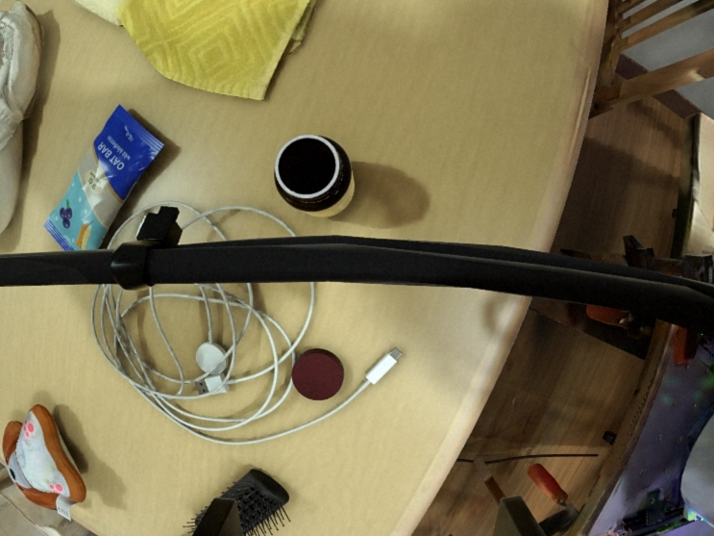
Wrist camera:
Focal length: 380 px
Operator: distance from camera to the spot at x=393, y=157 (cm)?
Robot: 28.3 cm.
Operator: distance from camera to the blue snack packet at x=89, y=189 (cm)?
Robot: 26.6 cm.
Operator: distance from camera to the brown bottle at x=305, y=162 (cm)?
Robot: 27.1 cm.
